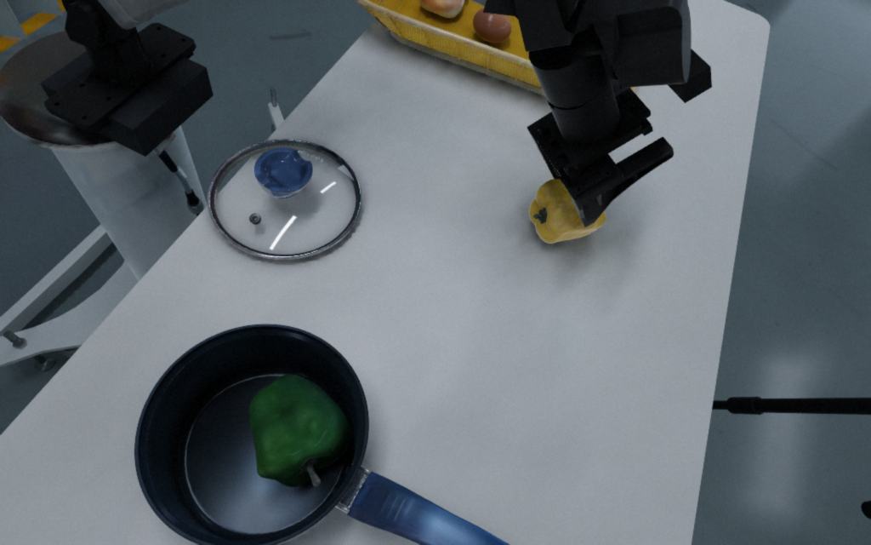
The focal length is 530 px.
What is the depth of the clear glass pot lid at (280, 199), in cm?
58.8
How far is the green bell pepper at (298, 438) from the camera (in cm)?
45.1
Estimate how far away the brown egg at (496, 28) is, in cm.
78.2
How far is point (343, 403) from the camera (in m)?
0.509
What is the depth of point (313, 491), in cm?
47.1
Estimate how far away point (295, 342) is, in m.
0.468
